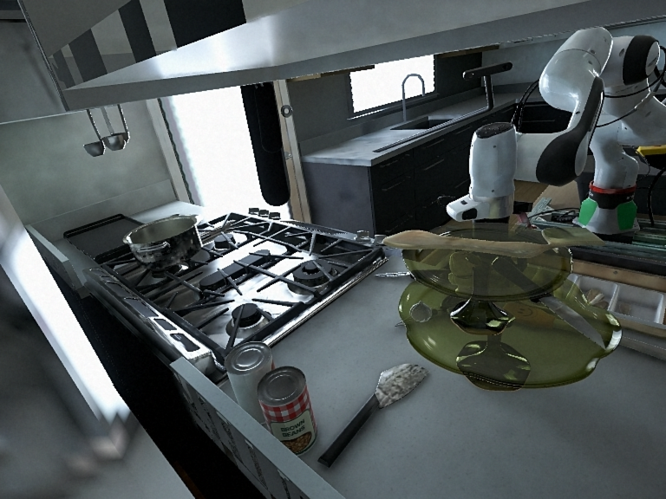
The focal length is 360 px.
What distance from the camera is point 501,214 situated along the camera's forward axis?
0.722m

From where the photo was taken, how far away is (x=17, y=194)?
151.0 centimetres

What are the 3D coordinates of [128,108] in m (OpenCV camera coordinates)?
(-0.998, -0.689, 1.745)

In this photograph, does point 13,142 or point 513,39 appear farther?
point 13,142

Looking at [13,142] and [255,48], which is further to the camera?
[13,142]

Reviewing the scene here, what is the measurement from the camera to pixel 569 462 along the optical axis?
1.533 ft

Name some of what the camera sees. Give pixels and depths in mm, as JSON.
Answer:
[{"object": "stovetop", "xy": [290, 313], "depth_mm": 786}, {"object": "metal pot", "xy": [172, 240], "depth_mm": 1053}, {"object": "glass stand", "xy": [486, 280], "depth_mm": 468}, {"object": "black handled knife", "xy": [584, 327], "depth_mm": 512}]

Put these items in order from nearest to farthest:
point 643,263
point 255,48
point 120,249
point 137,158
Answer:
point 255,48 → point 643,263 → point 120,249 → point 137,158

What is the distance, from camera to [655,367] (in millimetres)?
578

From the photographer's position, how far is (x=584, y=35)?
0.780 meters

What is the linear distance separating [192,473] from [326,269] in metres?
0.967

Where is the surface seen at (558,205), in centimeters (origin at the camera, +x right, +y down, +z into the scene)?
(99.1, -19.3, 157.2)

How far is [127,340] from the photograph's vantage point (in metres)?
1.026

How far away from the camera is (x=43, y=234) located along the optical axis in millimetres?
1586

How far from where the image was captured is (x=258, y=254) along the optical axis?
42.35 inches

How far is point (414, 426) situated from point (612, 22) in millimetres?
530

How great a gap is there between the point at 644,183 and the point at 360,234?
1022 mm

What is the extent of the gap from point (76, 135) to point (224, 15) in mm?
1879
